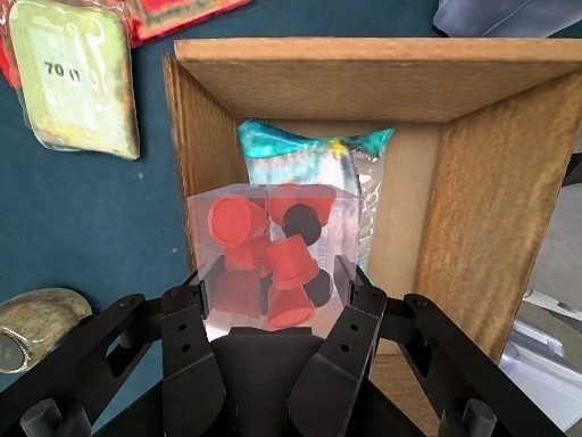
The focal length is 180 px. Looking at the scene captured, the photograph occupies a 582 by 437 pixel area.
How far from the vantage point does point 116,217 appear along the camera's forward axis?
0.249 metres

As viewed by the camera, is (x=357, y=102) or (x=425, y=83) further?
(x=357, y=102)

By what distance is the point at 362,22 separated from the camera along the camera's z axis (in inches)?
7.66

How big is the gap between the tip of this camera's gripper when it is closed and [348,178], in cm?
11.0

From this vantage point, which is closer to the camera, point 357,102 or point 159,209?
point 357,102

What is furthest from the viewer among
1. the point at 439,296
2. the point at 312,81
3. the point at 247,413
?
the point at 439,296

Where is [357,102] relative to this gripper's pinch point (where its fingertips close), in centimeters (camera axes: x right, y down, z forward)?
(6.8, -13.9, 3.0)

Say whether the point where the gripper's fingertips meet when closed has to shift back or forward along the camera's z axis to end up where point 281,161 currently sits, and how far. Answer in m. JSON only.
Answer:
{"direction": "forward", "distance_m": 0.049}

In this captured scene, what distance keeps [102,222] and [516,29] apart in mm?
508

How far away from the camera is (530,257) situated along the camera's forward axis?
0.139m

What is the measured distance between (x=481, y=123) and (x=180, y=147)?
26.4 centimetres

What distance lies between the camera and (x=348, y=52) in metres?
0.107

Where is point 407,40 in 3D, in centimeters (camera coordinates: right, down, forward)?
(6.7, -10.3, 10.5)

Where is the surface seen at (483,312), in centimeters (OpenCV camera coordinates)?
(18.1, 8.8, 17.1)

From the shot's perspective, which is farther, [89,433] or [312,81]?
[312,81]

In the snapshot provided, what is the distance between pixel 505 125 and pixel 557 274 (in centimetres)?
18.2

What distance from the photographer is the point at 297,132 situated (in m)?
0.218

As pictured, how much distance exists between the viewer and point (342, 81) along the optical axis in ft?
0.432

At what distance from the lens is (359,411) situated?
4.5 centimetres

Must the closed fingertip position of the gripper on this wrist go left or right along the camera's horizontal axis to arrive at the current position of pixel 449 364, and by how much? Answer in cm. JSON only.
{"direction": "right", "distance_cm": 5.7}

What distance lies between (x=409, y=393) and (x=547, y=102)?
1.090 ft

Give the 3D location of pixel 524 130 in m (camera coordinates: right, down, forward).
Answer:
(0.182, -0.069, 0.142)

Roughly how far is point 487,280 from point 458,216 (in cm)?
6.5

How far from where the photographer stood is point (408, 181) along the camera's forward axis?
9.01 inches

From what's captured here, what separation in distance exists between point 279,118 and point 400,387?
15.09 inches

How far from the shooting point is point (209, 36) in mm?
200

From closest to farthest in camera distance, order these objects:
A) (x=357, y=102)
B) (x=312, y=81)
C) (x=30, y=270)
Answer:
(x=312, y=81)
(x=357, y=102)
(x=30, y=270)
